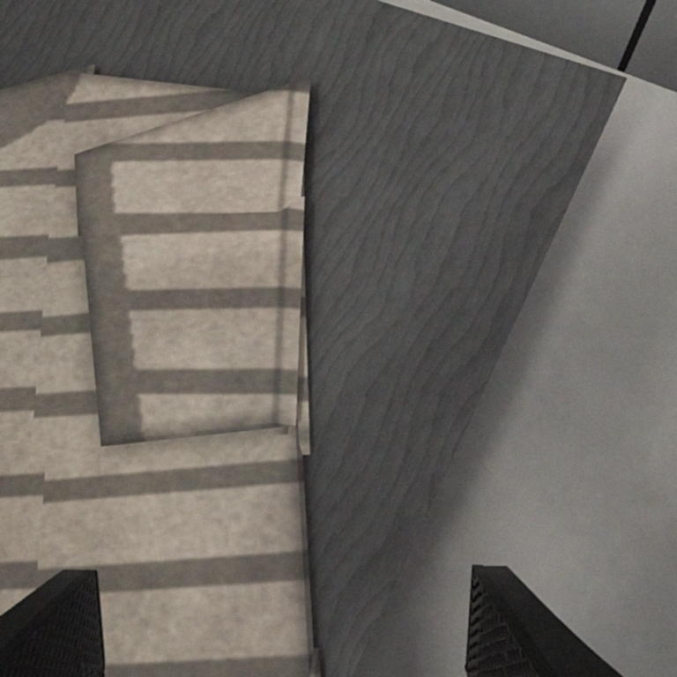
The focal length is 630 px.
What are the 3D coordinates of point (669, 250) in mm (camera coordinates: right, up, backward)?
(152, 40, -289)

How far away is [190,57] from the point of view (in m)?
0.230

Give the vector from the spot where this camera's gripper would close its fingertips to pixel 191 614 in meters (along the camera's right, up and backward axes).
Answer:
(-0.032, -0.029, -0.065)

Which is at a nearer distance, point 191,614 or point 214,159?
point 191,614

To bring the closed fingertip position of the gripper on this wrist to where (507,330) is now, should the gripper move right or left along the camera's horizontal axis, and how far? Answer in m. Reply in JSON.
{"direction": "right", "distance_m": 0.060}

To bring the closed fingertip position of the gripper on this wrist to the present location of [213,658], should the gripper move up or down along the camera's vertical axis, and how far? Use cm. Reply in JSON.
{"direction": "down", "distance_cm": 3.9}

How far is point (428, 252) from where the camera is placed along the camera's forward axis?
0.650 feet

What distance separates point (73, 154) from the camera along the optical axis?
0.221m

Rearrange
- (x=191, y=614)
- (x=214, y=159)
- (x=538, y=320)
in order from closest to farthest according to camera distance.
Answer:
1. (x=191, y=614)
2. (x=214, y=159)
3. (x=538, y=320)

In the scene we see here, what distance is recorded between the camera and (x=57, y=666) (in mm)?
94

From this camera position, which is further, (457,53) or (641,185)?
(641,185)

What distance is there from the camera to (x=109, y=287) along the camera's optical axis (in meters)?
0.201

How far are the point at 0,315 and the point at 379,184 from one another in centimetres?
13.3

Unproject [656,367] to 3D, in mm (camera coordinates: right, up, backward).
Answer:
(140, -13, -277)

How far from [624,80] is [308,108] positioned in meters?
0.103

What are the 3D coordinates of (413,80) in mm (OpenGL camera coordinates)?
(26, 88, -214)

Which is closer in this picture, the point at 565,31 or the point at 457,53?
the point at 457,53

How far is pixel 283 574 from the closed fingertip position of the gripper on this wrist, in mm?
67

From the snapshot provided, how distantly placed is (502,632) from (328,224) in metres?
0.143

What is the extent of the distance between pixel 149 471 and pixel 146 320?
46 millimetres

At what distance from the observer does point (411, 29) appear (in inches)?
8.65

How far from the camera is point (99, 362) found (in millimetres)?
194

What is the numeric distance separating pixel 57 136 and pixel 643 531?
27.5 centimetres

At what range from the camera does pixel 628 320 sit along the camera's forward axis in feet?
0.932

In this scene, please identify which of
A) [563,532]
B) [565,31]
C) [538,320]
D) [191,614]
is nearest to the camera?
[191,614]

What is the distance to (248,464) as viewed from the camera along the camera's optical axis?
18.5 centimetres

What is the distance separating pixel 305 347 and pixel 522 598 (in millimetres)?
112
